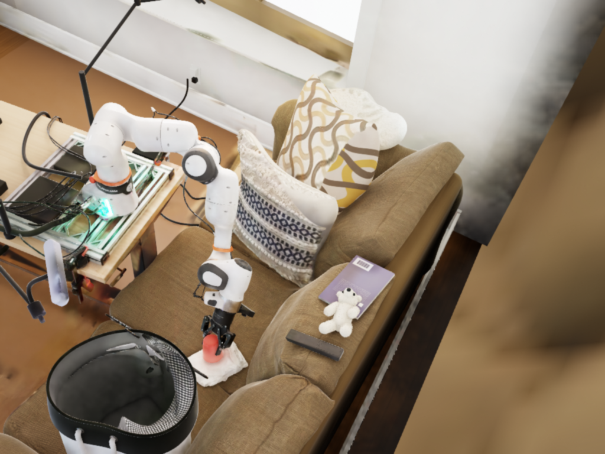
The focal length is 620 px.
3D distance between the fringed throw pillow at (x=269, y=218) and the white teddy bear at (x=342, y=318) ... 0.6m
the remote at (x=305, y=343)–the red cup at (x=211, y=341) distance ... 0.4m
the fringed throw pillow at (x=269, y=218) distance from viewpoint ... 2.4m
